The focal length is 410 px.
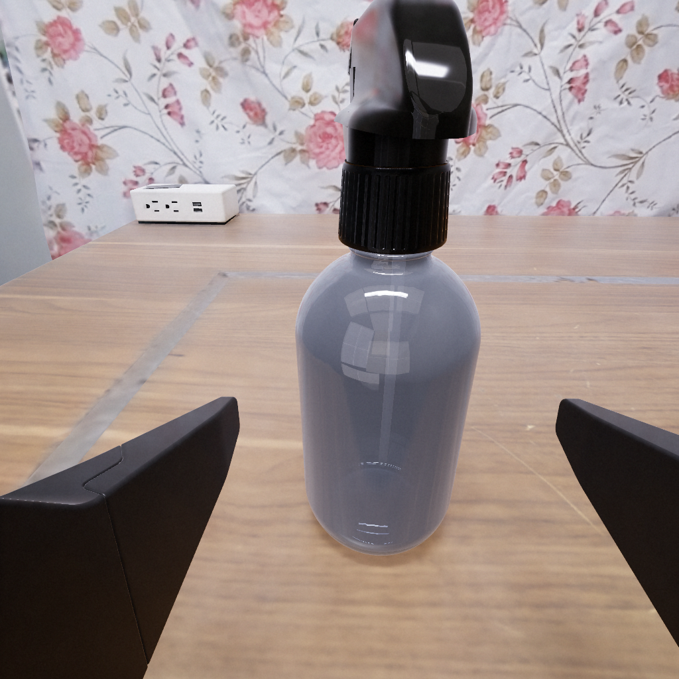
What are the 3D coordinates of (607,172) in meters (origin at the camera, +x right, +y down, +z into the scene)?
(0.411, -0.256, 0.623)

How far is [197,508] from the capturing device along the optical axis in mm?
88

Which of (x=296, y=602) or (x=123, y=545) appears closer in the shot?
(x=123, y=545)

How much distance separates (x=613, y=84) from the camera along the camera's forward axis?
0.57m

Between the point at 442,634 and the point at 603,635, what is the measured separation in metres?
0.06

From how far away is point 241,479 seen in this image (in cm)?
19.8

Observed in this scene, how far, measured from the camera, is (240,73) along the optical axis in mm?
593

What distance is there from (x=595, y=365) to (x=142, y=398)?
0.988ft

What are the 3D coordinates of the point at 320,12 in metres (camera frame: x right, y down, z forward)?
(-0.025, -0.439, 0.546)

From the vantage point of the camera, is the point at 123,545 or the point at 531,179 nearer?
the point at 123,545

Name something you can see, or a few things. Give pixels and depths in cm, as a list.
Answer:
- white power strip box [177, 203]: 59.9 cm
- clear bottle [374, 418]: 12.0 cm

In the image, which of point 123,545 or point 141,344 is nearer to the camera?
point 123,545

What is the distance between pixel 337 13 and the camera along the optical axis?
1.790ft

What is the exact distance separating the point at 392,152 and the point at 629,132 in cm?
69.9

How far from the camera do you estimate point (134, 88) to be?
616mm

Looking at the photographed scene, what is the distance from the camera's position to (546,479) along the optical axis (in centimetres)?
19.7

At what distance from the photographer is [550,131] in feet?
1.98

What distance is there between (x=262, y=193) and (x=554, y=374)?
55.1cm
